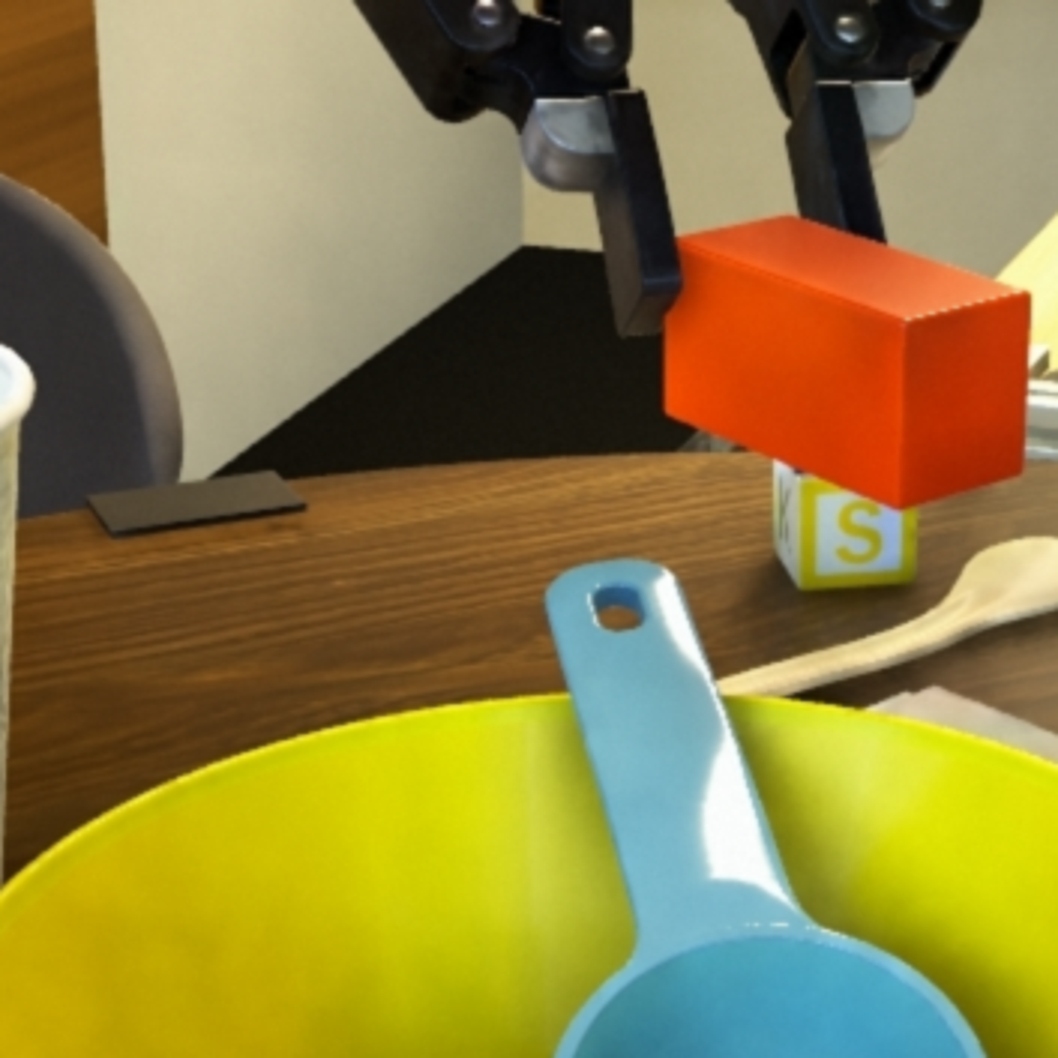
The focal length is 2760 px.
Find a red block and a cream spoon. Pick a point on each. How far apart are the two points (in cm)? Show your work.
Red block: pixel (831, 364), depth: about 43.4 cm
Cream spoon: pixel (975, 600), depth: about 64.2 cm
Gap in the image plane: about 4.9 cm
Depth gap = 64.2 - 43.4 = 20.8 cm
Total distance = sqrt(gap in the image plane^2 + depth gap^2) = sqrt(4.9^2 + 20.8^2) = 21.4 cm
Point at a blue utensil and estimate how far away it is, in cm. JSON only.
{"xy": [771, 1008], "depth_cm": 40.3}
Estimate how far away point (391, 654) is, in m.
0.617
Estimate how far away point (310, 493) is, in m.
0.713
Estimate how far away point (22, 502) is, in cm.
190.6
